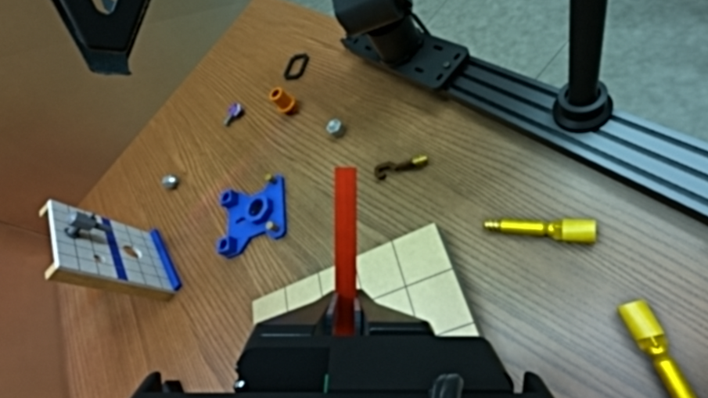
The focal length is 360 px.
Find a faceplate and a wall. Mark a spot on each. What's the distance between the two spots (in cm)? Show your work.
Faceplate: at (276, 213), depth ≈ 54.9 cm
Wall: at (84, 232), depth ≈ 54.5 cm
Offset across the image ≈ 28.9 cm
Depth offset = 54.9 - 54.5 = 0.4 cm
Straight-line distance = √(offset across the image² + depth offset²) = √(28.9² + 0.4²) = 28.9 cm
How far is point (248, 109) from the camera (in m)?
0.722
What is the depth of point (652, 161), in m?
0.332
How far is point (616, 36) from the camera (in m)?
1.199
